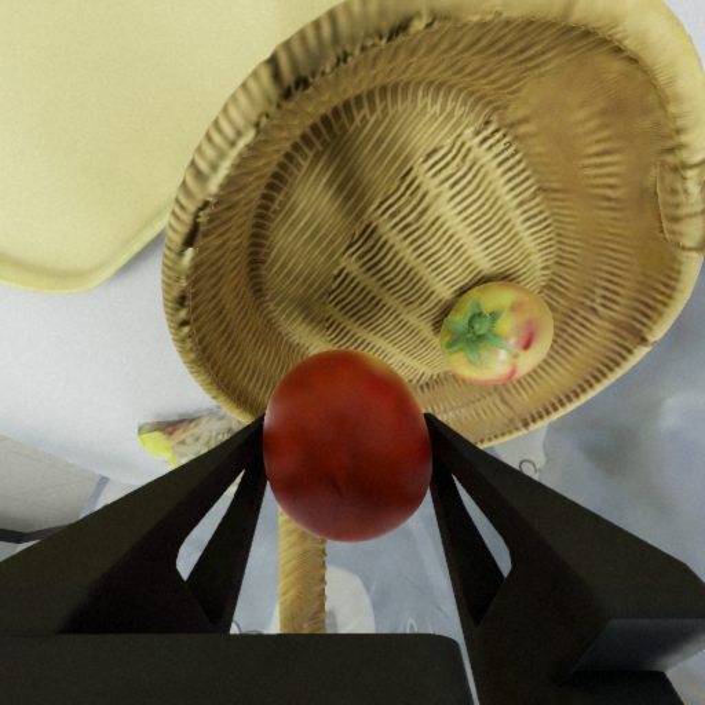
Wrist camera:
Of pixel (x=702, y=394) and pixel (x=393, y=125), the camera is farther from pixel (x=702, y=394).
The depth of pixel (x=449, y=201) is 0.15 meters.
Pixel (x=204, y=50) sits 0.10 meters from the camera.
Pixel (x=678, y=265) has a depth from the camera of 0.12 meters.
